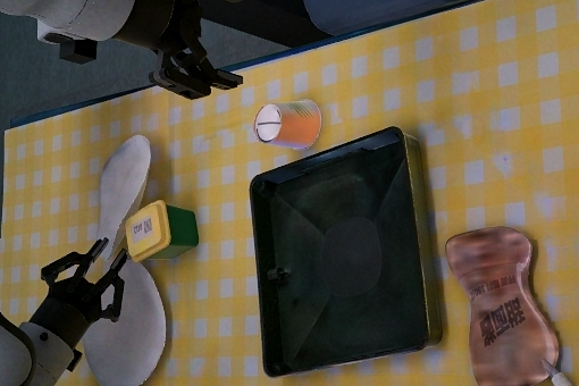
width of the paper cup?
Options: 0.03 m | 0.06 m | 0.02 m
0.06 m
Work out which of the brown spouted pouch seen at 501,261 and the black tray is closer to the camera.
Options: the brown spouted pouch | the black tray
the brown spouted pouch
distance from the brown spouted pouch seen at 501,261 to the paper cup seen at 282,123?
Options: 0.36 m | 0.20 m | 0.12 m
0.36 m
